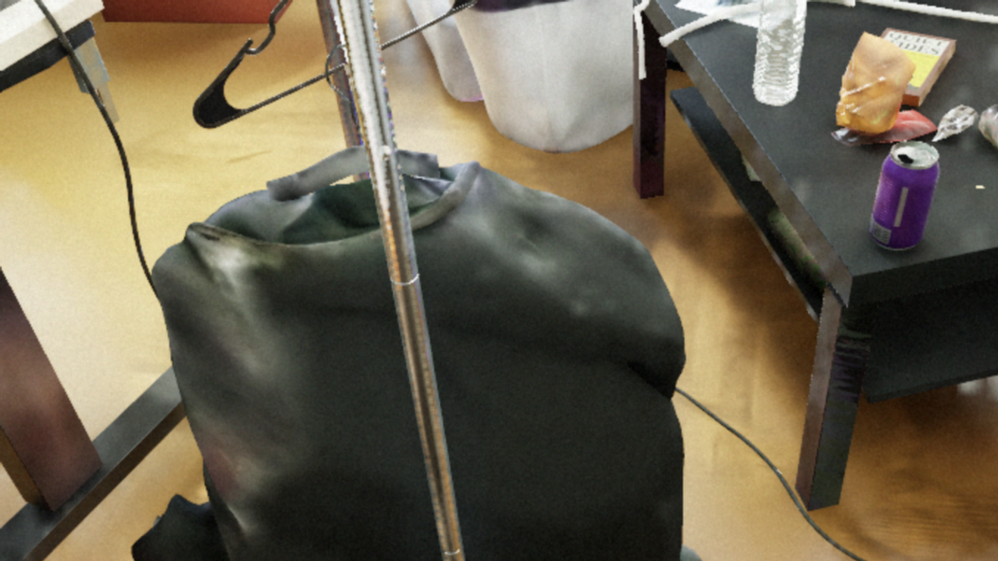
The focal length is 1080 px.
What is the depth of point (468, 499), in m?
1.105
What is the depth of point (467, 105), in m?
2.482
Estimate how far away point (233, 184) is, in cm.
230.2
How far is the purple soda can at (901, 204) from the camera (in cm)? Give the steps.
Actual span ~ 13.0 cm
Edges: (890, 250), (918, 141)
Apparent span = sqrt((918 - 890)**2 + (250 - 141)**2) = 113 px
Distance = focal length * actual span / apparent span = 1080 * 13.0 / 113 = 124.2 cm
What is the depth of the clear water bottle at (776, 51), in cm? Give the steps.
Actual span ~ 6.2 cm
Edges: (756, 49), (800, 54)
Apparent span = sqrt((800 - 756)**2 + (54 - 49)**2) = 44 px
Distance = focal length * actual span / apparent span = 1080 * 6.2 / 44 = 152.2 cm
